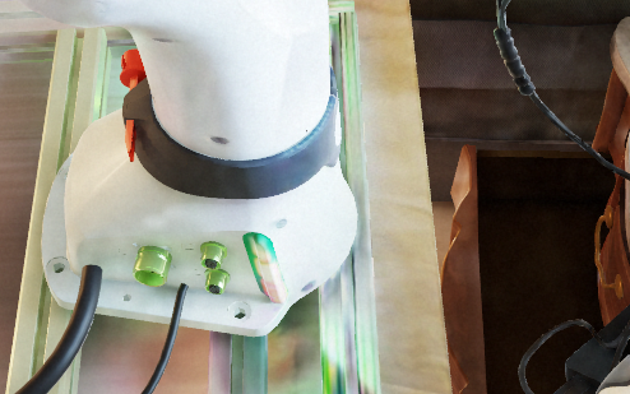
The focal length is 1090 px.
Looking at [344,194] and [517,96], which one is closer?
[344,194]

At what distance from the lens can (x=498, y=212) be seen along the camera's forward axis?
132.5cm

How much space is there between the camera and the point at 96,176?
0.708m

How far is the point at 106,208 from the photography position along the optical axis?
0.696 meters

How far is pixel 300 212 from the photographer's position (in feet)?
2.256

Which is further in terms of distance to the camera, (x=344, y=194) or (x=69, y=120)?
(x=69, y=120)

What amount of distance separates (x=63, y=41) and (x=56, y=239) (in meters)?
0.214

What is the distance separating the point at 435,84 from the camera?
143.7 cm

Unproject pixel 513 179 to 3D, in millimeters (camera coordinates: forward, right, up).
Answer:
(1303, 236, 21)

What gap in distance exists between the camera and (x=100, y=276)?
2.318 feet

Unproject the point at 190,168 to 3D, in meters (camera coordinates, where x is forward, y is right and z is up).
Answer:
(0.646, -0.074, 0.017)

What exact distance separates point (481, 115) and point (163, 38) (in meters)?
1.003

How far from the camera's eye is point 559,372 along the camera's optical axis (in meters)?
1.194

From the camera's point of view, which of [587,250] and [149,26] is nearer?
[149,26]

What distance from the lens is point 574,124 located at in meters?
1.510

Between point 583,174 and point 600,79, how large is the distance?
17.9 centimetres

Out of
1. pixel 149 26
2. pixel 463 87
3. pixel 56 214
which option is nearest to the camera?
pixel 149 26

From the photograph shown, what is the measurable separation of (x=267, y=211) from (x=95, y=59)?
0.295 meters

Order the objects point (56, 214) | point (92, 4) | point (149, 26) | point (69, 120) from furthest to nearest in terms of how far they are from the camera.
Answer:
point (69, 120)
point (56, 214)
point (149, 26)
point (92, 4)

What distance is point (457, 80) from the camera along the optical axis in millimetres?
1426

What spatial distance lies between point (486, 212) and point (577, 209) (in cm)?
10.9

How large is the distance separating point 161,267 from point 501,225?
2.291 feet

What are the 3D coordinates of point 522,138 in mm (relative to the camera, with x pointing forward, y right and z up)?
(1552, 294, 83)
